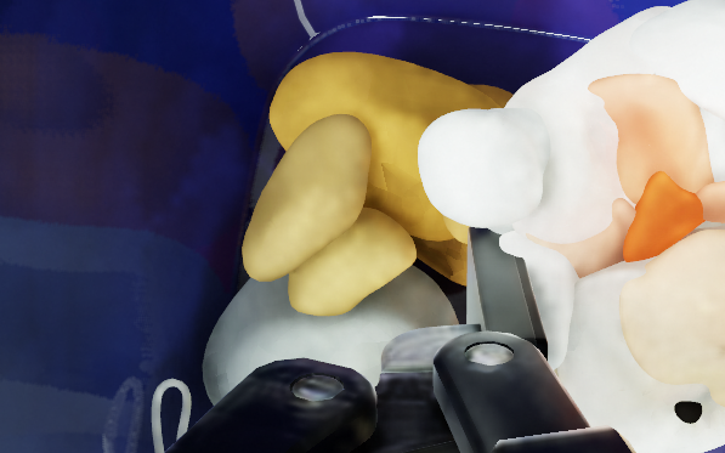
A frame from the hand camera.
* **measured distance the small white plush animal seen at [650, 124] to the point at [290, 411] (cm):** 6.7
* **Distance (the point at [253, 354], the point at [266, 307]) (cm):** 0.8
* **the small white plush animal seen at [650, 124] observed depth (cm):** 15.4
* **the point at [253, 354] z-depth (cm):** 20.1
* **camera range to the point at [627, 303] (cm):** 14.6
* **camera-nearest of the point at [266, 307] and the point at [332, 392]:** point at [332, 392]
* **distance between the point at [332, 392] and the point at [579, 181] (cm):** 5.0
